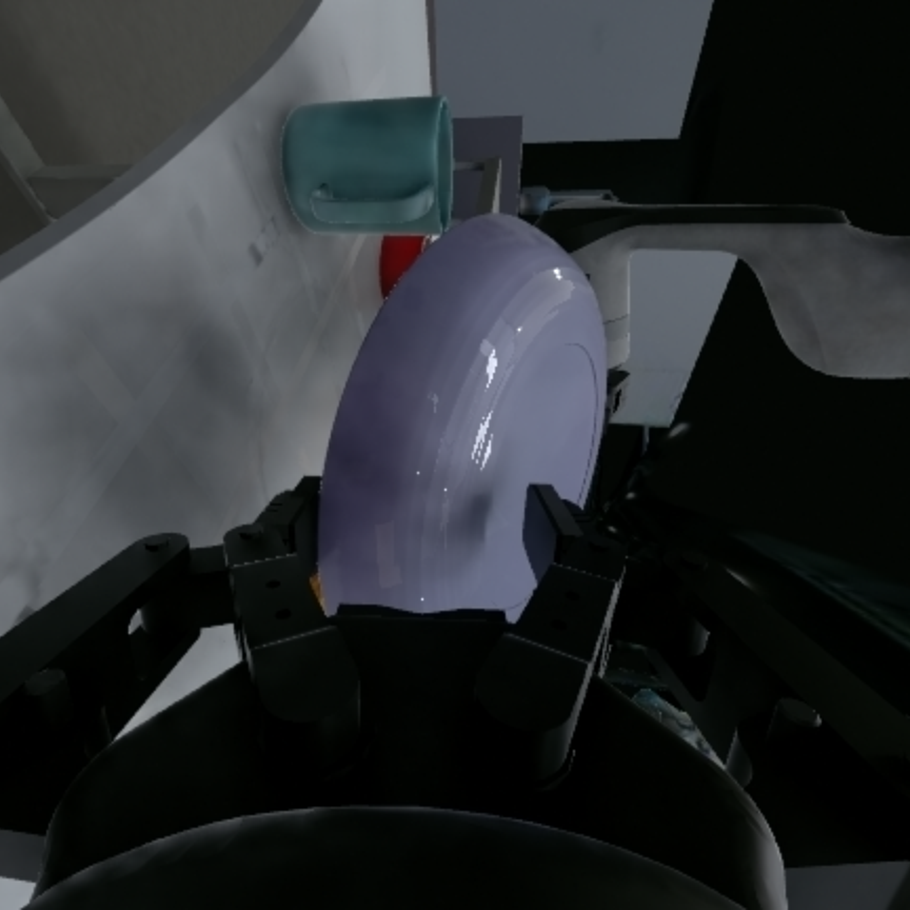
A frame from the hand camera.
the teal mug located at column 390, row 192 vertical offset from gripper line, tool frame (m) = 0.12 up
measured depth of the teal mug located at column 390, row 192 (m) = 0.29
